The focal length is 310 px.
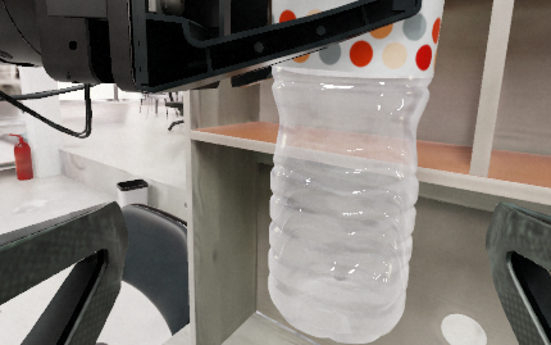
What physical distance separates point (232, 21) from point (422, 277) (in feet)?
1.221

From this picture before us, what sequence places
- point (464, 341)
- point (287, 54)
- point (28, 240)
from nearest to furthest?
point (28, 240) < point (287, 54) < point (464, 341)

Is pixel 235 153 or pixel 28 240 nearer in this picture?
pixel 28 240

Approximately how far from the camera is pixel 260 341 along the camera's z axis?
1.691 feet

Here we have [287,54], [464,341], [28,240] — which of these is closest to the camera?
[28,240]

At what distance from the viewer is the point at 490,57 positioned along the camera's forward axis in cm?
18.1

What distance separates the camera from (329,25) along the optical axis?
0.087 m

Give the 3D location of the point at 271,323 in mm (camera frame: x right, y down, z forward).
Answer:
(1, 247, 550)

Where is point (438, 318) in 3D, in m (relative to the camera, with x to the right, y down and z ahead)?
(0.207, 0.175, 0.381)

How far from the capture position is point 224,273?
48.6cm

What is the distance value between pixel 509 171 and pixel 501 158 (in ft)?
0.168

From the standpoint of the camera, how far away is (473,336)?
0.361 meters

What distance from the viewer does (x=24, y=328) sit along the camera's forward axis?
1556 mm

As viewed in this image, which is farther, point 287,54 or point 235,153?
point 235,153

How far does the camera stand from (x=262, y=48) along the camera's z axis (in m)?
0.082

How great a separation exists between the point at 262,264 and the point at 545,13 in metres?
0.504

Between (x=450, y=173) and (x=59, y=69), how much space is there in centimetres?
22.8

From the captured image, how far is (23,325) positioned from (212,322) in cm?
156.1

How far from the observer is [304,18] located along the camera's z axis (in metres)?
0.081

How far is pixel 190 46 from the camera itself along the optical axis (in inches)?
3.67

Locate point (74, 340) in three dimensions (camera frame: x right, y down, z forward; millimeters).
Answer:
(-39, 32, 70)

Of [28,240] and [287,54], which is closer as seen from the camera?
[28,240]

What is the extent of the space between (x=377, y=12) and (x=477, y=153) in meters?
0.164
